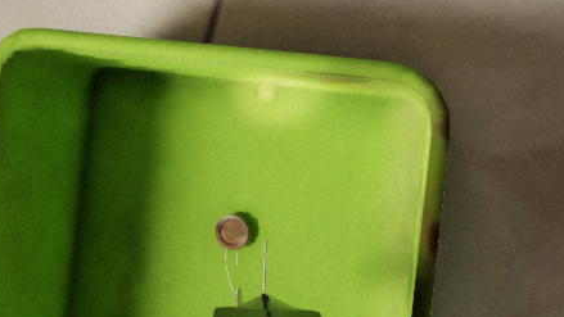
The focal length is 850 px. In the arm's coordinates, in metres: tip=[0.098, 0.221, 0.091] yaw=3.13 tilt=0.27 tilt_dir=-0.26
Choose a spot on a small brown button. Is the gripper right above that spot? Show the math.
Small brown button: at (238, 230)
Going straight down, the gripper lands at: (282, 284)
Gap right in the picture: about -0.014 m
Gap up in the picture: about 0.016 m
Picture right, in the arm's axes = (cos(yaw), sin(yaw)) = (cos(3.13), sin(3.13)) = (-1.000, 0.012)
Picture up, in the arm's axes = (-sin(yaw), cos(yaw)) = (-0.012, -1.000)
Move = gap right * picture right + gap up * picture up = -0.014 * (-1.000, 0.012) + 0.016 * (-0.012, -1.000) = (0.014, -0.016) m
Goal = tip + move = (0.098, 0.221) + (0.014, -0.016) = (0.112, 0.205) m
Length of the move = sqrt(0.014^2 + (-0.016)^2) = 0.021 m
Lined up (within 0.02 m)? 0.021 >= 0.02, so no
